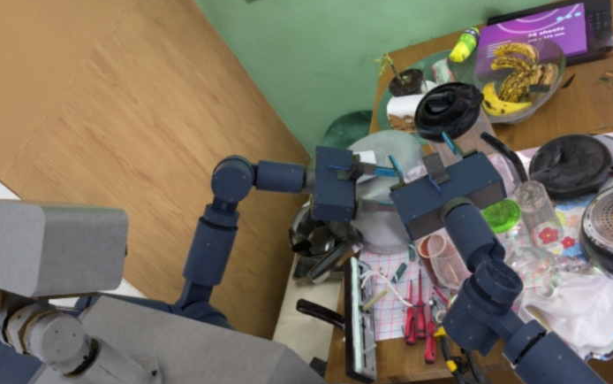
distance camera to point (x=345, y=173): 1.2 m
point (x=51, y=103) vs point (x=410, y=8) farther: point (x=410, y=8)
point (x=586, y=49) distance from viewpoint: 1.5 m
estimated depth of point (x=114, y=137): 1.6 m
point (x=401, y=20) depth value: 1.9 m
